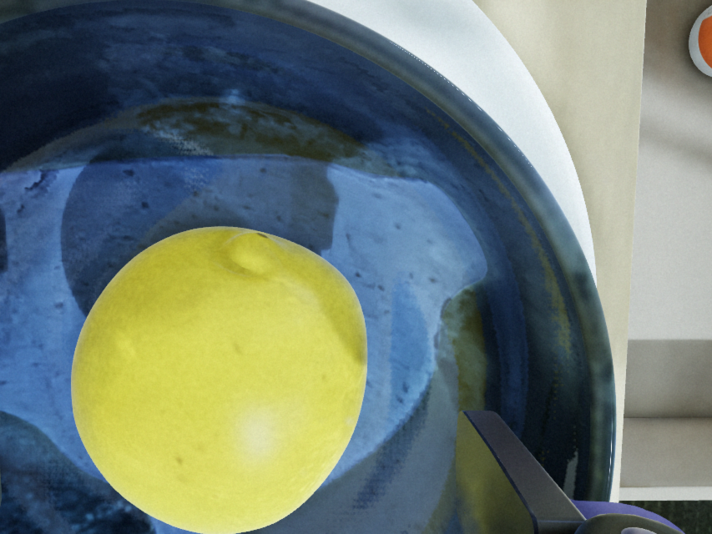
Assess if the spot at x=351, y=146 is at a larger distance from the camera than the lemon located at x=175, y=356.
yes

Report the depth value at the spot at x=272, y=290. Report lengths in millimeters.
approximately 99 mm

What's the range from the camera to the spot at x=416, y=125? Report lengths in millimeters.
approximately 108 mm

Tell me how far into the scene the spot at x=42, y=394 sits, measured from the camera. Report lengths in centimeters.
approximately 14.5 cm

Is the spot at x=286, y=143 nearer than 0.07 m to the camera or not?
no

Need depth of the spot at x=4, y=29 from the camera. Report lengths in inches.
approximately 3.6 in

